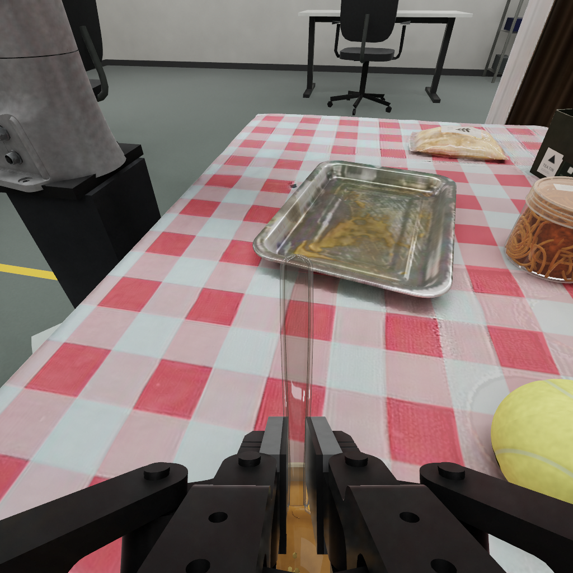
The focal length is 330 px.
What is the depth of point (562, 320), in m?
0.273
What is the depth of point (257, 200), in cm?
43.2
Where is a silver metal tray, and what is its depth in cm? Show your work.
Pixel: (374, 254)
Edges: (287, 201), (454, 242)
Span in the image = sqrt((454 - 287)**2 + (242 - 201)**2) = 172 px
True span ~ 18.4 cm
Depth = focal length * true span / span in the image = 330 * 18.4 / 172 = 35.3 cm
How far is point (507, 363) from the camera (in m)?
0.242
